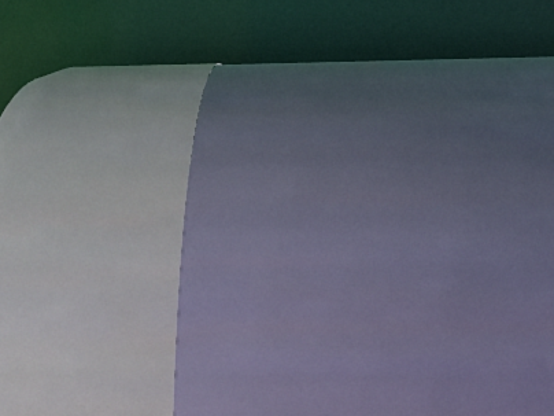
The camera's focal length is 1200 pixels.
the spot at column 259, row 385 camera distance:
6.4 centimetres
the spot at column 405, row 0 camera distance:
10.9 centimetres
the spot at column 40, row 0 camera distance:
11.0 centimetres
the spot at column 187, row 165 camera distance:
7.3 centimetres
the spot at column 78, row 297 camera distance:
6.7 centimetres
